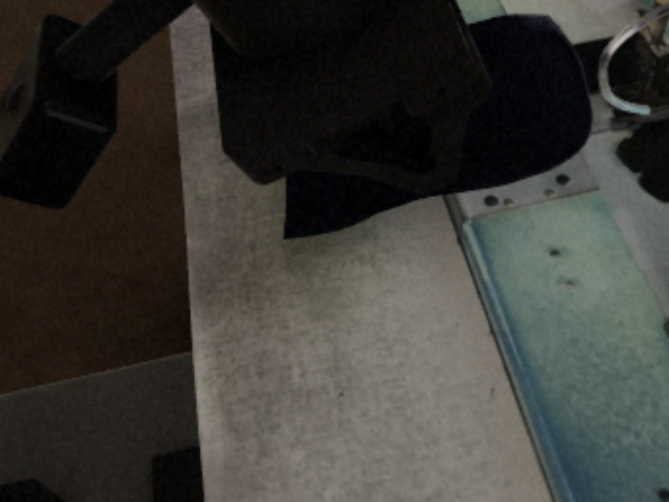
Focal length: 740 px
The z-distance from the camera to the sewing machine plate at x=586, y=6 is three hundred forty-eight millimetres.
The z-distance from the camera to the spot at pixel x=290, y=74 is one hundred eighty-six millimetres.
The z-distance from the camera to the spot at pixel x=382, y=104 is one hundred seventy-three millimetres.
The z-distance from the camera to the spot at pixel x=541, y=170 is two hundred eighty-one millimetres.
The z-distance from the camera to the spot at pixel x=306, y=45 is one hundred eighty-four millimetres.
